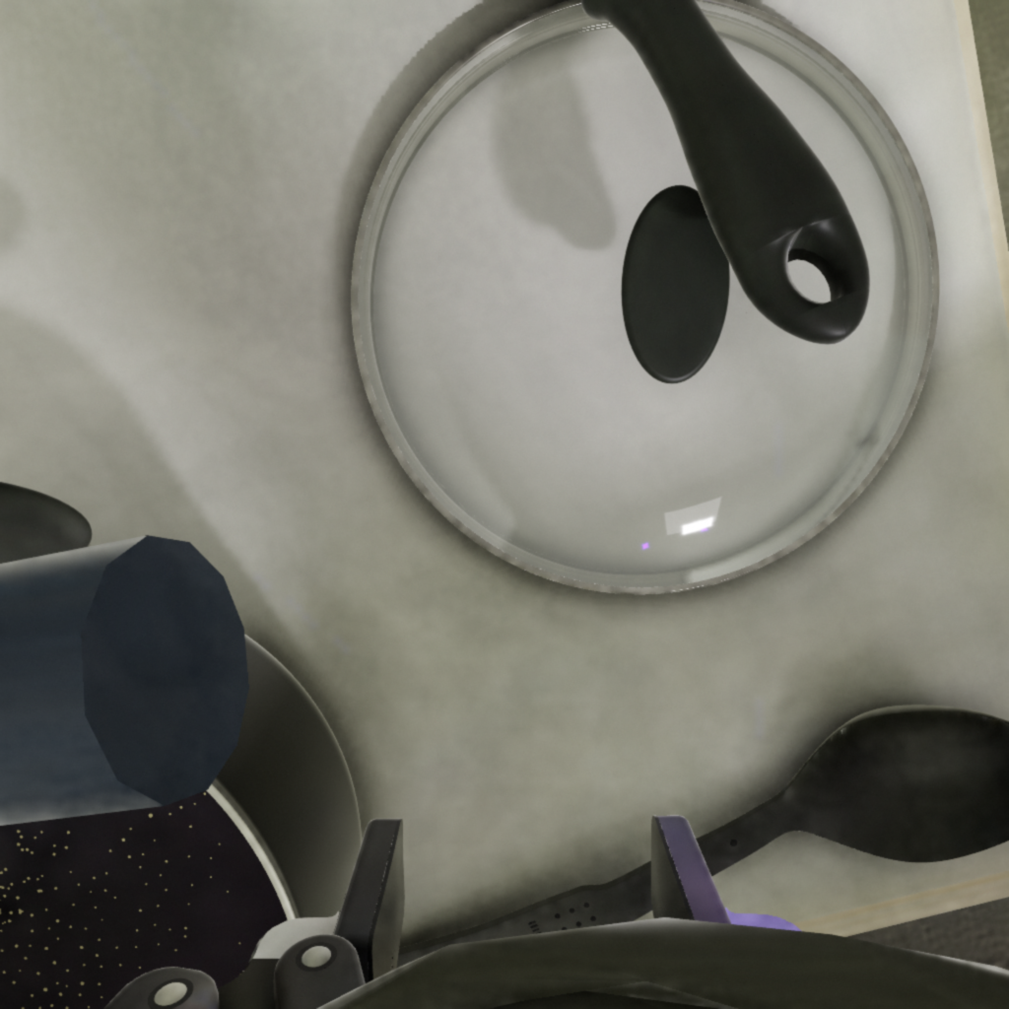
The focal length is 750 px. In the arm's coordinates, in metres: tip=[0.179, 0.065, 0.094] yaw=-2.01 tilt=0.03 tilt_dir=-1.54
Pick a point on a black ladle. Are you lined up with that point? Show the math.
Black ladle: at (916, 771)
Spot straight below the gripper: (506, 628)
Error right in the image ~ 0.179 m
Error up in the image ~ -0.063 m
Image right, in the arm's axes = (cos(yaw), sin(yaw)) = (cos(-2.01), sin(-2.01)) = (-0.425, -0.905)
Image up, in the arm's axes = (-sin(yaw), cos(yaw)) = (0.905, -0.425)
Move = error right * image right + error up * image up = 0.179 * (-0.425, -0.905) + (-0.063) * (0.905, -0.425) = (-0.133, -0.135) m
New position = tip + move = (0.179, 0.065) + (-0.133, -0.135) = (0.046, -0.070) m
Length of the move = sqrt((-0.133)**2 + (-0.135)**2) = 0.190 m
Lined up (within 0.02 m)? 0.190 >= 0.02, so no
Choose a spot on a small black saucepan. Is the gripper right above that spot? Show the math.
Small black saucepan: at (770, 191)
Spot straight below the gripper: (506, 628)
Error right in the image ~ 0.068 m
Error up in the image ~ 0.152 m
Image right, in the arm's axes = (cos(yaw), sin(yaw)) = (cos(-2.01), sin(-2.01)) = (-0.425, -0.905)
Image up, in the arm's axes = (-sin(yaw), cos(yaw)) = (0.905, -0.425)
Move = error right * image right + error up * image up = 0.068 * (-0.425, -0.905) + 0.152 * (0.905, -0.425) = (0.109, -0.126) m
New position = tip + move = (0.179, 0.065) + (0.109, -0.126) = (0.288, -0.061) m
Length of the move = sqrt(0.109**2 + (-0.126)**2) = 0.167 m
Lined up (within 0.02 m)? 0.167 >= 0.02, so no
